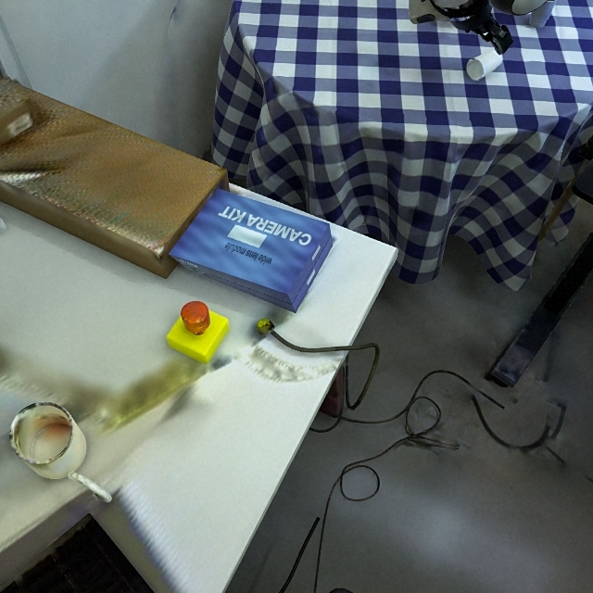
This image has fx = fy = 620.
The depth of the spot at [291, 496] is 61.1 inches.
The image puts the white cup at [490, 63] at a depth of 48.8 inches.
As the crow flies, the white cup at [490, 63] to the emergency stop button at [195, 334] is 32.3 inches.
